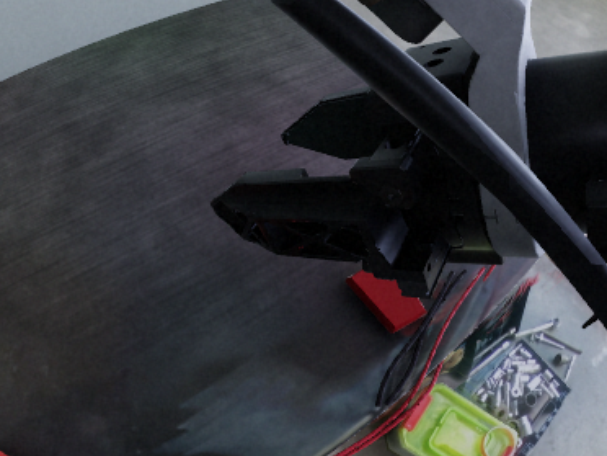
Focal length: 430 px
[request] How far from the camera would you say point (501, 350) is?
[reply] About 110.0 cm.
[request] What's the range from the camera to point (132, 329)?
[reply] About 29.4 cm.
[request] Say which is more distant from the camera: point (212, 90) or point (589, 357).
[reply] Point (589, 357).
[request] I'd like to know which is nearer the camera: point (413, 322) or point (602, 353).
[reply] Point (413, 322).
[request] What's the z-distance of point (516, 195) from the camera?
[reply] About 4.8 cm.
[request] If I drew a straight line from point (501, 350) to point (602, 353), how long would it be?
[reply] About 39.5 cm.
